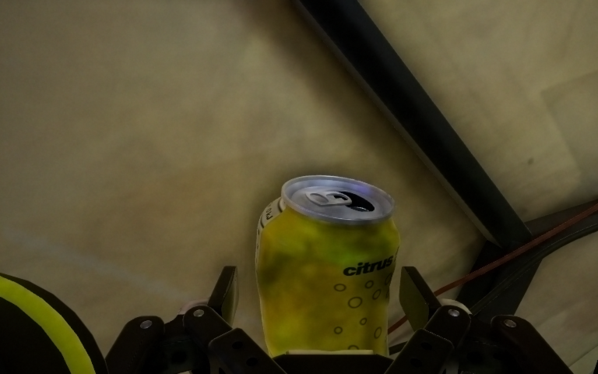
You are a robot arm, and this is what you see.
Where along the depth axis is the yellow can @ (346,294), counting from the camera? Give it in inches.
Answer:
5.8 inches
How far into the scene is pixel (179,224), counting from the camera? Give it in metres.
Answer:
0.168 metres
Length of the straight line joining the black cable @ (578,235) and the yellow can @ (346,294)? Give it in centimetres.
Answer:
19.7 centimetres
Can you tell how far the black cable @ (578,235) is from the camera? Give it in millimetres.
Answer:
231 millimetres
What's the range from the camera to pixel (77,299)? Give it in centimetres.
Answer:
16.4 centimetres
